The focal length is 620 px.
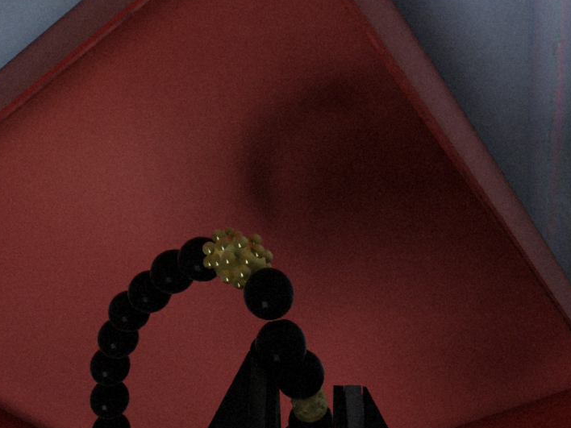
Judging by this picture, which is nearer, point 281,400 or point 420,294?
point 420,294

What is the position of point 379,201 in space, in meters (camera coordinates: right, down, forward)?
(0.030, -0.004, 0.197)

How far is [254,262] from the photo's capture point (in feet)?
0.329

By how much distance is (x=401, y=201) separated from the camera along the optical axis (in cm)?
19.7

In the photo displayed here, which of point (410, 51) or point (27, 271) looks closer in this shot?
point (410, 51)

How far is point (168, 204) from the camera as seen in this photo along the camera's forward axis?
200mm

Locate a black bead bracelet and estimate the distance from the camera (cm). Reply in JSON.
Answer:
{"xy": [188, 264], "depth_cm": 10.8}

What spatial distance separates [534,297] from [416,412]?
8.4cm

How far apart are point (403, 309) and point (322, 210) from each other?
5.8 centimetres

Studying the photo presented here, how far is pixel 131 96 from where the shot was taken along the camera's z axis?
0.174 metres

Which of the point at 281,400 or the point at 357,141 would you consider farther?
the point at 281,400

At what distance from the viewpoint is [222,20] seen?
15.9 centimetres

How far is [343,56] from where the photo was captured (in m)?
0.165

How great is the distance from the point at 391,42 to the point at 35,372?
214 mm

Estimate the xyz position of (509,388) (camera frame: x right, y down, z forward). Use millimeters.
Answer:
(96, 75, 264)

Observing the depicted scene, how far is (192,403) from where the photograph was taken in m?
0.275

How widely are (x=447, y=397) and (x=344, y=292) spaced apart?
0.083 meters

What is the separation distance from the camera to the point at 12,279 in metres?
0.224
